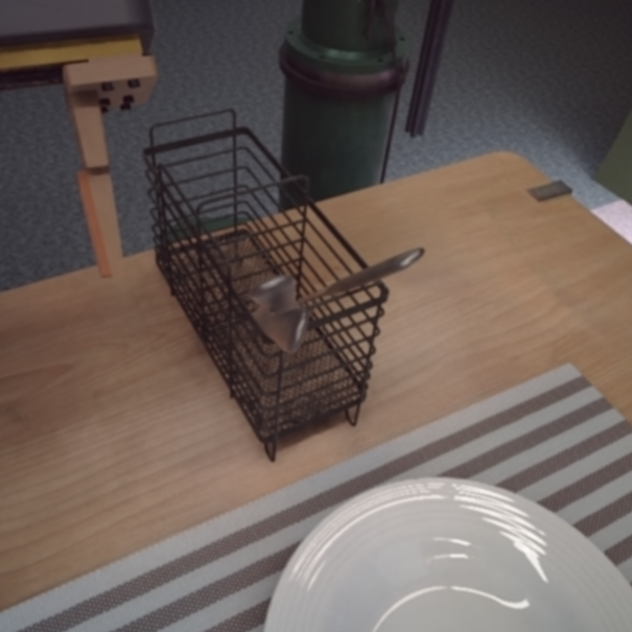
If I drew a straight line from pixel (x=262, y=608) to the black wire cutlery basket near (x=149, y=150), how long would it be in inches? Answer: Approximately 12.0 inches
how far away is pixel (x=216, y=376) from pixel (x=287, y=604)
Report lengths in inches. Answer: Approximately 7.5 inches
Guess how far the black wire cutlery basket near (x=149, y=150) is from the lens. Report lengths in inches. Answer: Approximately 18.6 inches
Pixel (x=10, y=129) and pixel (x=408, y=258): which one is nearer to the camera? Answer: Pixel (x=408, y=258)
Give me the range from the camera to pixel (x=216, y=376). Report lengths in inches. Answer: Approximately 19.8 inches
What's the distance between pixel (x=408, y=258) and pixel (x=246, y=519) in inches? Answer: Approximately 8.6 inches
